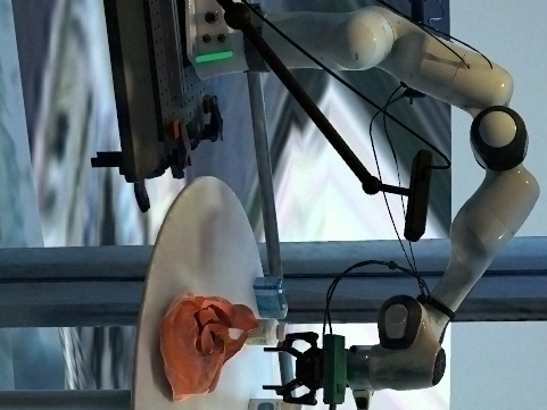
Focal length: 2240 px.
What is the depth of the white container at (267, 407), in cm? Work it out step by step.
Actual size: about 7.1 cm
Opposite edges: (248, 408), (280, 409)
Size in pixels = sqrt((280 - 248)^2 + (409 - 408)^2) = 32 px
Distance = focal length * actual size / size in pixels = 2240 * 7.1 / 32 = 497.0 cm
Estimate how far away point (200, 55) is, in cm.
433.9
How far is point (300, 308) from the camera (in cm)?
545.5
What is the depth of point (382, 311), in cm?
420.0
